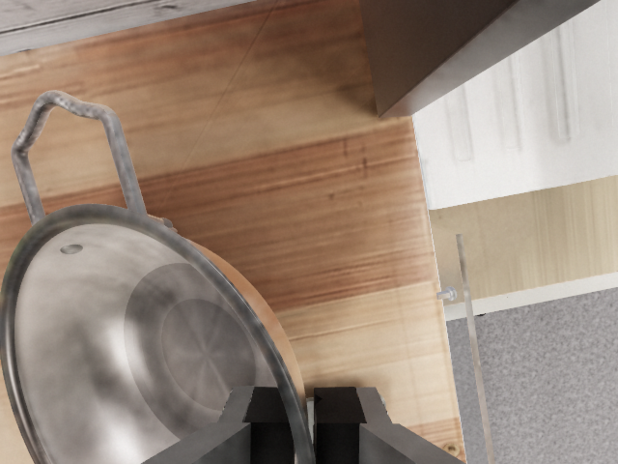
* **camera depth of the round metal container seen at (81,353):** 0.110 meters.
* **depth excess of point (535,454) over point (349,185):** 0.698 meters.
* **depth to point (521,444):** 0.821 meters.
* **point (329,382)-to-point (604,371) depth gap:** 0.658 meters.
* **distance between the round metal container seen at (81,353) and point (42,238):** 0.048 meters.
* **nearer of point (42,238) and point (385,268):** Point (42,238).
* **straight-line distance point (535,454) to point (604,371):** 0.259 meters.
